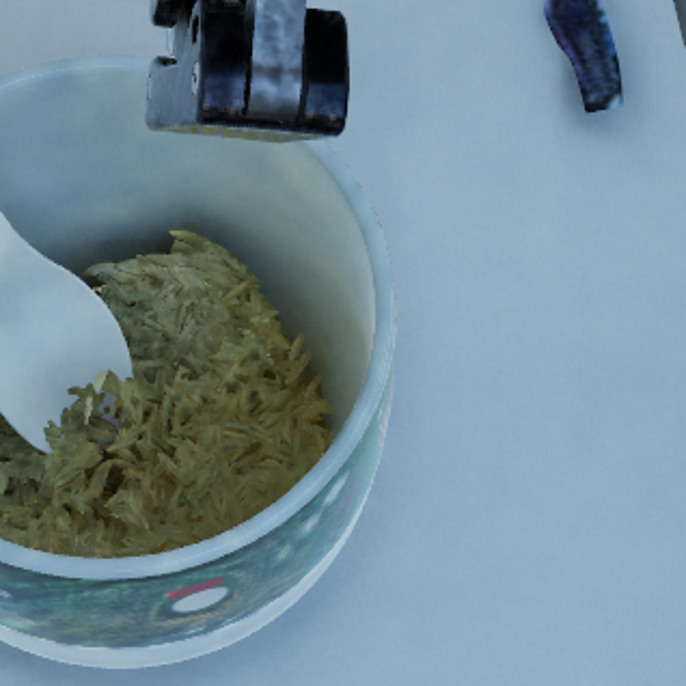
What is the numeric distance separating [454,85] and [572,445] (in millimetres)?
94

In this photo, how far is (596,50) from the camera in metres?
1.262

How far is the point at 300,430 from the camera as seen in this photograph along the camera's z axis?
1.207 meters

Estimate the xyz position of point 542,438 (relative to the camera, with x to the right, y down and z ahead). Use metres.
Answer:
(0.045, 0.021, 1.226)

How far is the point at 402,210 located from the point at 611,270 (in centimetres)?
5.0

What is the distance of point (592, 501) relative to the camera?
1.220 meters

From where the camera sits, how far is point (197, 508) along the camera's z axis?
47.08 inches

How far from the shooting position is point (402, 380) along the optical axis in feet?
4.043

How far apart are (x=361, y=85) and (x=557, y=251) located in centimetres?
6.1

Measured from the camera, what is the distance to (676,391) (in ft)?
4.038

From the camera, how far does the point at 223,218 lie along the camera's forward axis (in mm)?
1215

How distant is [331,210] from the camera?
116.7 centimetres

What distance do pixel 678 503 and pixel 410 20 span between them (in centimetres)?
13.5

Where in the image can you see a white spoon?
[35,344]

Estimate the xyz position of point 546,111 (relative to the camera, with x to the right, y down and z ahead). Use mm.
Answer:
(47, -53, 1259)
